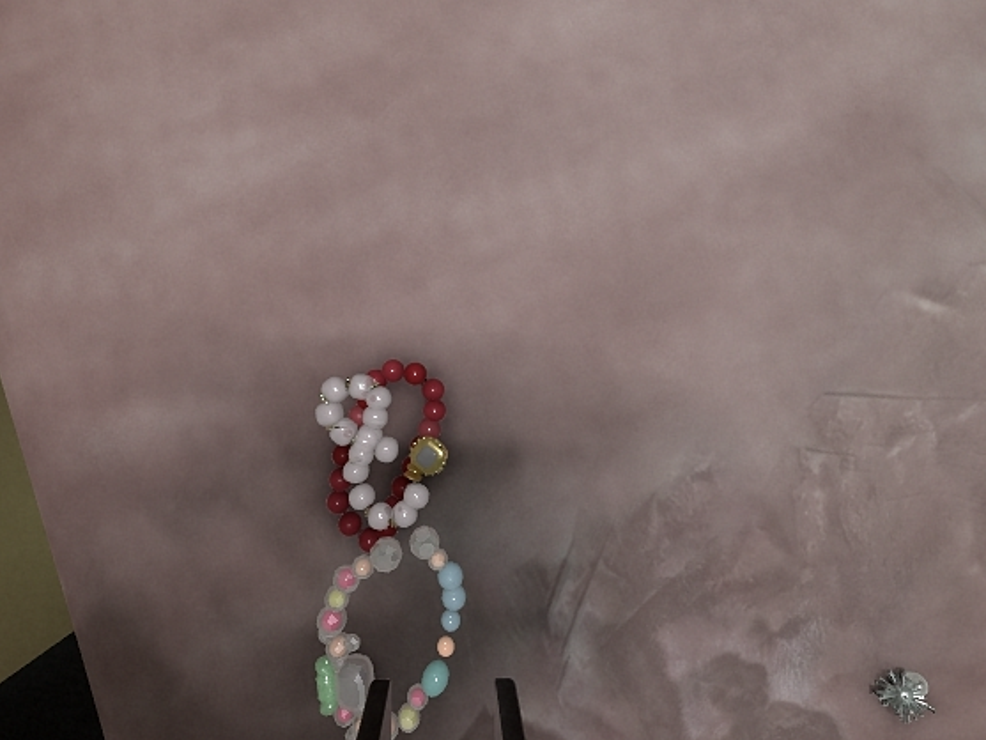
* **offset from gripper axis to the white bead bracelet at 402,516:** Left 1 inch, up 2 inches
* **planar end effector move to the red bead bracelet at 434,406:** Left 0 inches, up 3 inches
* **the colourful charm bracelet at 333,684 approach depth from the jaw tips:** 2 inches
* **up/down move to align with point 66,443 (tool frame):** Up 3 inches
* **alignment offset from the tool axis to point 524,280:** Right 1 inch, up 6 inches
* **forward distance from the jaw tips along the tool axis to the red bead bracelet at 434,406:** 2 inches
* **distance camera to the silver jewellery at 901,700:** 7 inches
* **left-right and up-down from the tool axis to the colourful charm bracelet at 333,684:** Left 2 inches, down 1 inch
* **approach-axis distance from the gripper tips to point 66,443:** 2 inches
